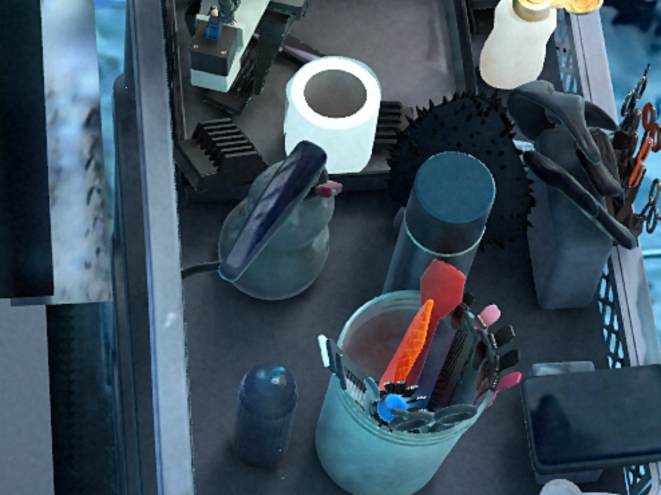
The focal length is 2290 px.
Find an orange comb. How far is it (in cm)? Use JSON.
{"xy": [416, 343], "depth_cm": 154.5}
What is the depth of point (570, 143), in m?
1.71
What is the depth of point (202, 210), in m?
1.78
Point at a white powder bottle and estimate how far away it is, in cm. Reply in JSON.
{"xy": [527, 32], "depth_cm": 176.8}
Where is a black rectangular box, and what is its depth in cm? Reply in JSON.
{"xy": [584, 419], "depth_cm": 165.6}
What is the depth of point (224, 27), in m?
1.69
